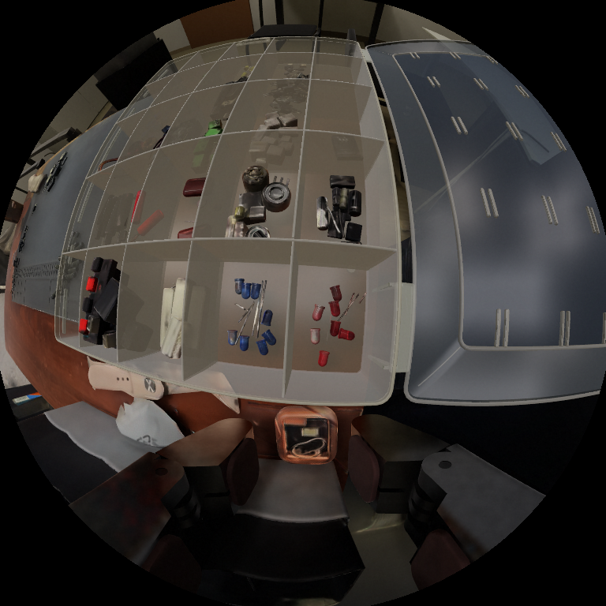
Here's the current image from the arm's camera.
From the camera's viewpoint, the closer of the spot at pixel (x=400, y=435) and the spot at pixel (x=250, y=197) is the spot at pixel (x=400, y=435).
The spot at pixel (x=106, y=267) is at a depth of 3.7 inches.
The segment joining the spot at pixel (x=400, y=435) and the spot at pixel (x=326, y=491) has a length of 2.3 inches.
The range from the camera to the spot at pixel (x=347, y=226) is 4.7 inches.
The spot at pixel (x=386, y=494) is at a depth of 2.2 inches.
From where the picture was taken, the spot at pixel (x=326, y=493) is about 3.4 inches away.
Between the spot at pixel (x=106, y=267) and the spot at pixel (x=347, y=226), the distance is 6.1 inches.
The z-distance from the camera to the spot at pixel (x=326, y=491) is 3.5 inches.
